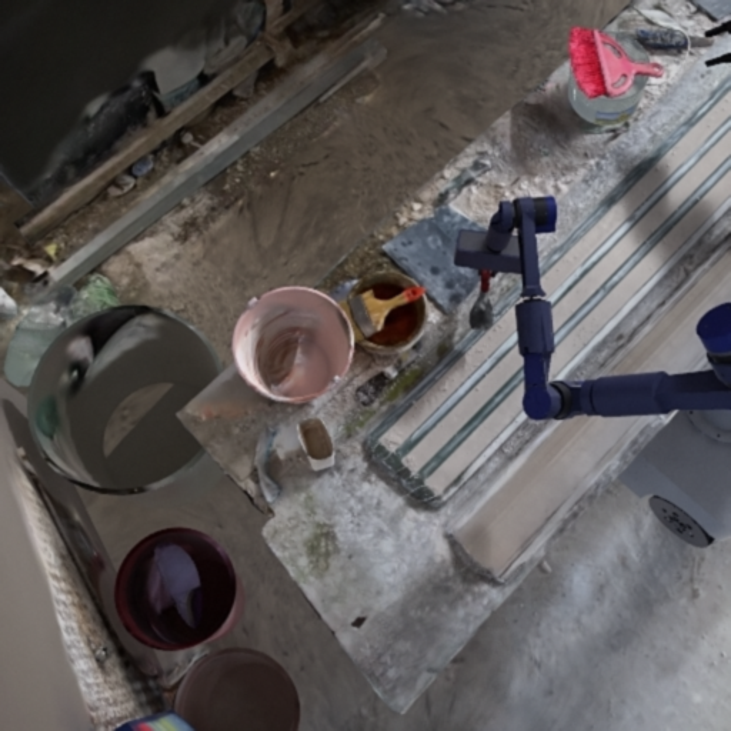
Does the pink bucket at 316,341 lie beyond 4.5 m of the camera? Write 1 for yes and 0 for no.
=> 0
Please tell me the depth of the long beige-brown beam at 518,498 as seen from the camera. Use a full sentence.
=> Seen from the camera, the long beige-brown beam at 518,498 lies at a depth of 1.89 m.
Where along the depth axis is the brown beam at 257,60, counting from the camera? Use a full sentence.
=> The range from the camera to the brown beam at 257,60 is 2.92 m.
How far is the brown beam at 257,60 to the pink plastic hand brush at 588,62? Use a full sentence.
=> The distance of the brown beam at 257,60 from the pink plastic hand brush at 588,62 is about 1.22 m.
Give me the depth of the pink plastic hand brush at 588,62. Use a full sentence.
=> The camera's distance to the pink plastic hand brush at 588,62 comes out to 2.08 m.
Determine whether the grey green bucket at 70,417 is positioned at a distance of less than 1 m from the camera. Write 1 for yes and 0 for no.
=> 0
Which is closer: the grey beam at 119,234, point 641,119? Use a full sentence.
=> Of the grey beam at 119,234 and point 641,119, nearest the camera position is point 641,119.
